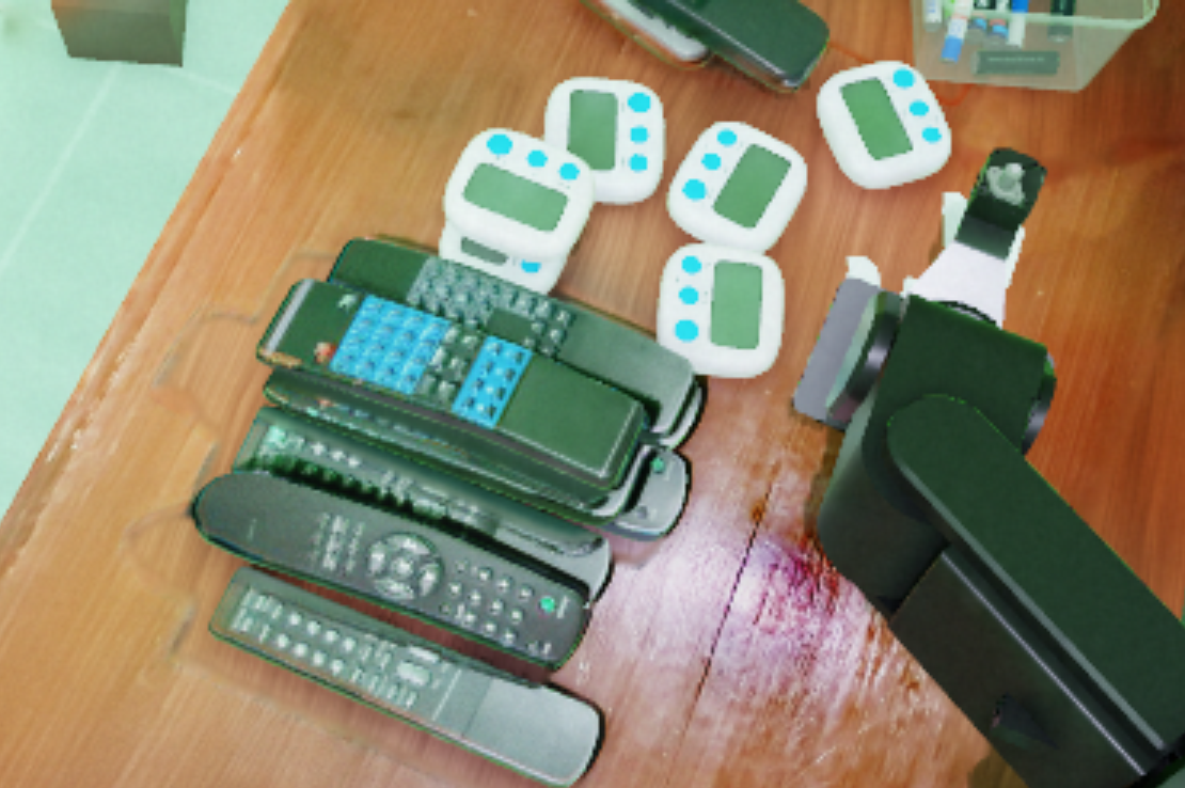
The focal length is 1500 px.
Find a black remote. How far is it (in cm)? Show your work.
Position in the image: (382, 334)
Edges: (275, 312), (633, 444)
Size in pixels = sqrt((633 - 275)^2 + (444 - 312)^2) = 382 px
True size ≈ 19.4 cm
Distance = focal length * true size / size in pixels = 1500 * 19.4 / 382 = 76.2 cm
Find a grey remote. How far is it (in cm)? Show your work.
Position in the image: (514, 738)
Edges: (221, 596), (592, 755)
Size in pixels = sqrt((592 - 221)^2 + (755 - 596)^2) = 404 px
True size ≈ 19.4 cm
Distance = focal length * true size / size in pixels = 1500 * 19.4 / 404 = 72.0 cm
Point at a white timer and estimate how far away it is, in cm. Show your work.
Position in the image: (728, 177)
Edges: (682, 162), (790, 216)
Size in pixels = sqrt((790 - 682)^2 + (216 - 162)^2) = 121 px
True size ≈ 6.7 cm
Distance = focal length * true size / size in pixels = 1500 * 6.7 / 121 = 83.1 cm
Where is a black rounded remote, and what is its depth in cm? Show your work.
Position in the image: (430, 581)
Edges: (199, 494), (581, 630)
Size in pixels = sqrt((581 - 199)^2 + (630 - 494)^2) = 405 px
True size ≈ 19.7 cm
Distance = focal length * true size / size in pixels = 1500 * 19.7 / 405 = 73.0 cm
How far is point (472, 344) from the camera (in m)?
0.731
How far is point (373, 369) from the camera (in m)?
0.729
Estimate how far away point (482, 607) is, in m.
0.713
